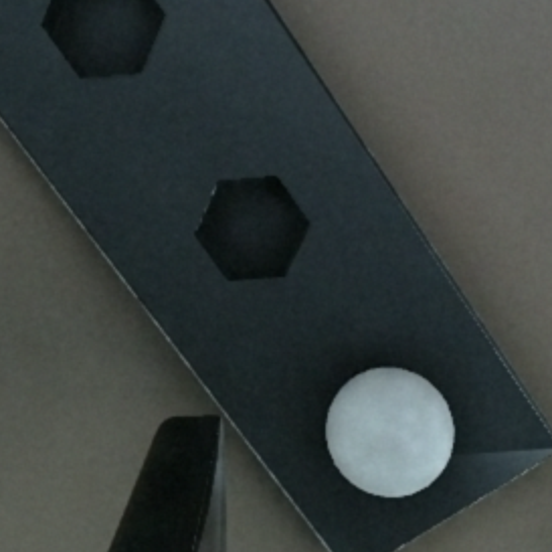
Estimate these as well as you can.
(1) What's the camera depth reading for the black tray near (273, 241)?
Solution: 0.118 m
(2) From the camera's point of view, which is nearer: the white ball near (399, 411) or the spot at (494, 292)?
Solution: the white ball near (399, 411)
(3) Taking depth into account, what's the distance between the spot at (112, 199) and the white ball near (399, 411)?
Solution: 0.054 m
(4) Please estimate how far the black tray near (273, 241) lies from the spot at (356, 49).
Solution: 0.034 m
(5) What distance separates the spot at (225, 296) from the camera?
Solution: 0.114 m
